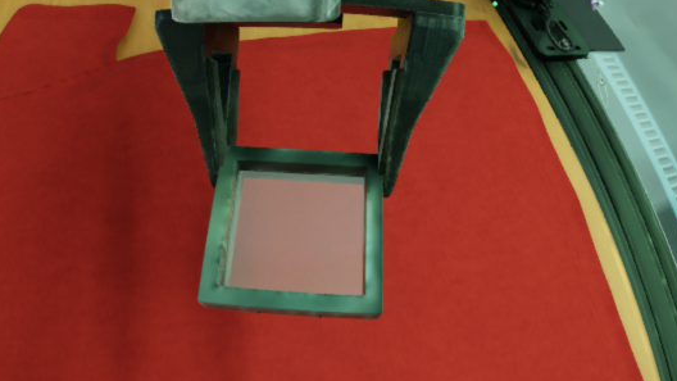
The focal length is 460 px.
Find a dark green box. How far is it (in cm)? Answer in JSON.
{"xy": [296, 200], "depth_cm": 19.1}
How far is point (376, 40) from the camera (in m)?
0.423
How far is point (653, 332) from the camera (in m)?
0.292
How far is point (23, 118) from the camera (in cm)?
36.9
